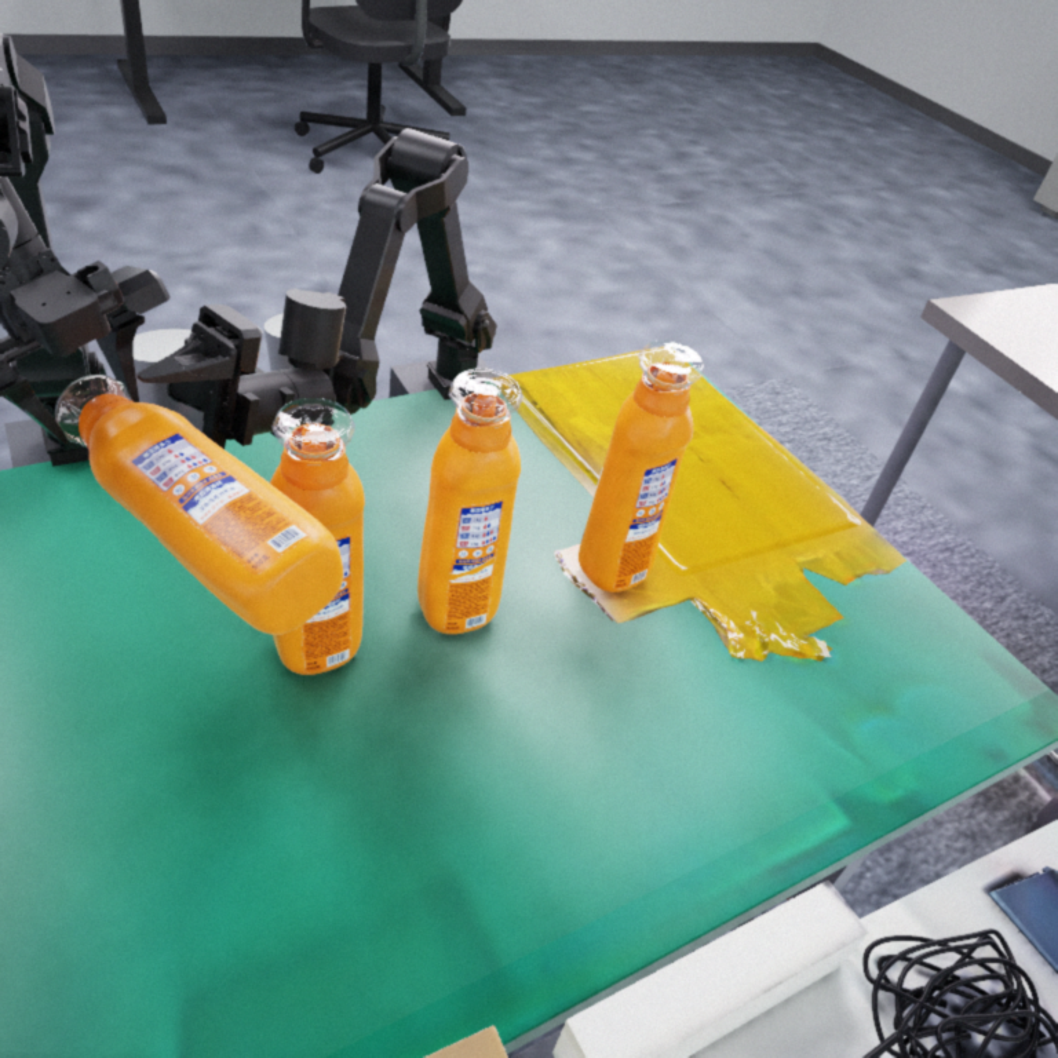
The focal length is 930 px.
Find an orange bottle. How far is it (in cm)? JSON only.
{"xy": [261, 547], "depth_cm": 65.0}
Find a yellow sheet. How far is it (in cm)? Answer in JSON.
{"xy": [739, 558], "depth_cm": 114.8}
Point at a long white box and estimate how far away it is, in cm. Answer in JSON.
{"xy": [670, 1000], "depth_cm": 69.7}
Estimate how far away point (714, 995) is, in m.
0.705
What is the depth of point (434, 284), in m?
1.168
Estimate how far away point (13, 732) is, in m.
0.835
